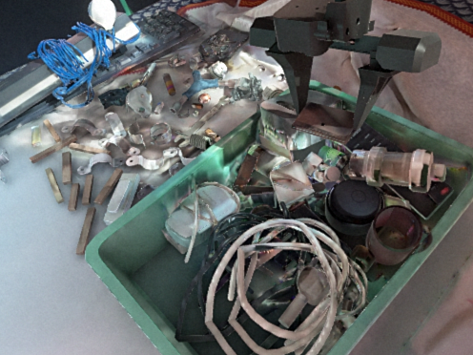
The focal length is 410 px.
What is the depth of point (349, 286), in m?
0.443
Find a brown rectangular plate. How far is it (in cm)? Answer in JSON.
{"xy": [311, 117], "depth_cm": 45.4}
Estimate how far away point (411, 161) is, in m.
0.441
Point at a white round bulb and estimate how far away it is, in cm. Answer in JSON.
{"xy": [100, 7], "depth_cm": 70.0}
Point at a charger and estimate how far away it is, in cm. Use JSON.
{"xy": [211, 203], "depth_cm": 49.2}
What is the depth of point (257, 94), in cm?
66.9
